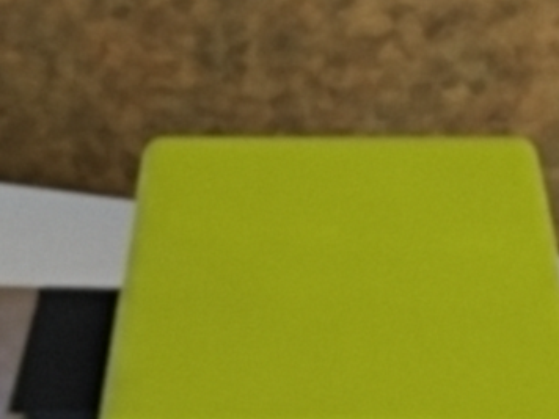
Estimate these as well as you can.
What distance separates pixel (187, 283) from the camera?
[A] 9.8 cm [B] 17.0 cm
A
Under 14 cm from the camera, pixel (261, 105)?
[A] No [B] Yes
A
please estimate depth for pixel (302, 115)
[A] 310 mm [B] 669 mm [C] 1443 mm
A
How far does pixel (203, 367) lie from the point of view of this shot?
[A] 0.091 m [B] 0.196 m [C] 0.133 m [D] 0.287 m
A
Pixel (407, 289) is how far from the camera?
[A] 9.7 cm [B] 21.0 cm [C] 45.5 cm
A
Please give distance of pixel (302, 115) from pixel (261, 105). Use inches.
0.4 in
